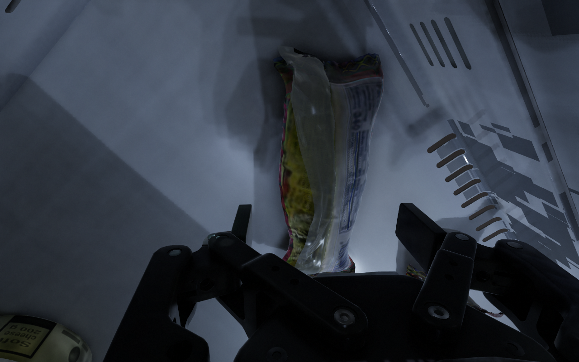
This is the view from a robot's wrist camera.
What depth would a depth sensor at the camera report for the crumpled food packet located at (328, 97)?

149 mm.

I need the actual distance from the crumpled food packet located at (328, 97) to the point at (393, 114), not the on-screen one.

68 mm.

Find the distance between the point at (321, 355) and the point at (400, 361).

19 mm.

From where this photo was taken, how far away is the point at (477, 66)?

131 mm.

